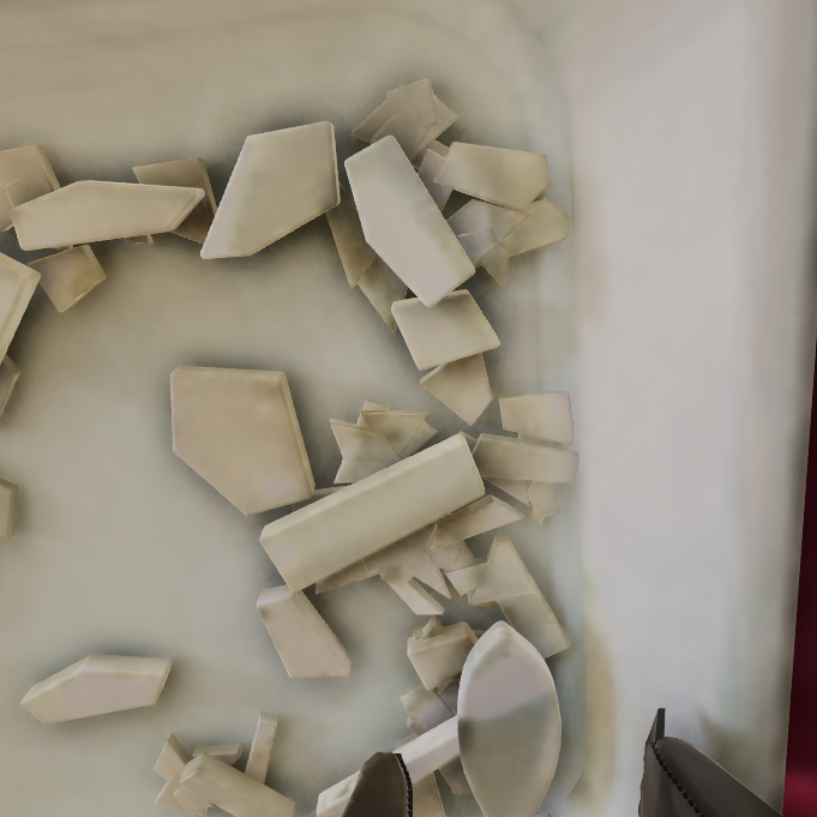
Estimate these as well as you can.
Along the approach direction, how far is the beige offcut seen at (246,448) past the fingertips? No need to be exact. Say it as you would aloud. Two centimetres
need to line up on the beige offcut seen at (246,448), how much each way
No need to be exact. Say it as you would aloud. Three centimetres to the left; three centimetres up
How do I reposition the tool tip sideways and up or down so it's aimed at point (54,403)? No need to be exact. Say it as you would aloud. Six centimetres to the left; four centimetres up
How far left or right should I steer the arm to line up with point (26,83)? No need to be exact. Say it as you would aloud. Five centimetres to the left
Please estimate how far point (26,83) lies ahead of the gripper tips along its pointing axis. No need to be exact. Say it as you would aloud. Two centimetres
